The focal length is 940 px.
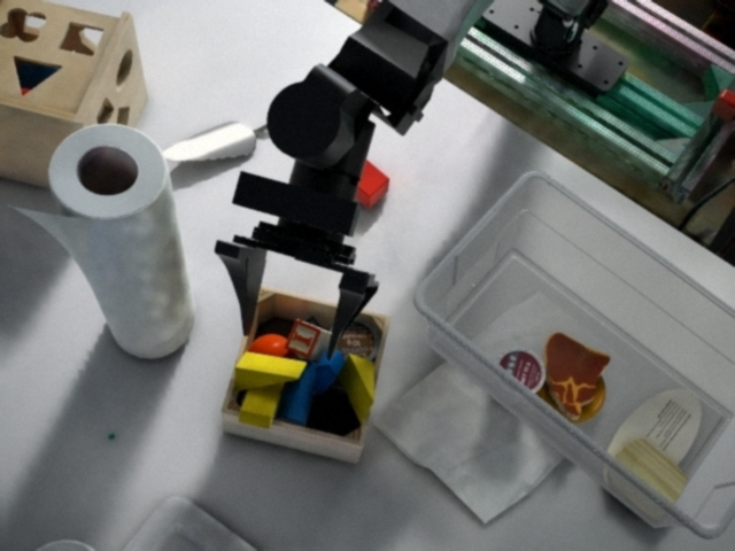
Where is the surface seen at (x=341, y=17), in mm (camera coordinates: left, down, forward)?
(31, -312, 1138)

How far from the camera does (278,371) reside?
85.1 centimetres

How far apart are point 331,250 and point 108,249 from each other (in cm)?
17.0

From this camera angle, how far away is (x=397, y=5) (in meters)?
0.762

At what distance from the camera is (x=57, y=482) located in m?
0.866

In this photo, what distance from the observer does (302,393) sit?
2.821 ft

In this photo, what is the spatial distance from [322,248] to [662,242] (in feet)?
1.565

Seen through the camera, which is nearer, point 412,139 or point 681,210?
point 412,139

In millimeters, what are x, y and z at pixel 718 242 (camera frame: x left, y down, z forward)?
(-860, -80, 2303)

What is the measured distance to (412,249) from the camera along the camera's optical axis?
1.008 meters

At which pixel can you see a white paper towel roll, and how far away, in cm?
[116, 229], 68.7 cm

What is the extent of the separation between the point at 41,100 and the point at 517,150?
51.6 cm

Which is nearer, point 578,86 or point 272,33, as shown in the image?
point 272,33

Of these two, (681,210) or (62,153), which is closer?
(62,153)

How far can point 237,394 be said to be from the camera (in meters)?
0.907

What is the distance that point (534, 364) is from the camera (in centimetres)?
90.8

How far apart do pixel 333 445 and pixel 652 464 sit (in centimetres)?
31.3

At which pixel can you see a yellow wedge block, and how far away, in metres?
[288, 370], 0.854 metres

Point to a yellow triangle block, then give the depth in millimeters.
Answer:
(360, 377), 861 millimeters

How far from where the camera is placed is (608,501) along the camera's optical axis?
90.7cm

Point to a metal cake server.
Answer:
[215,140]
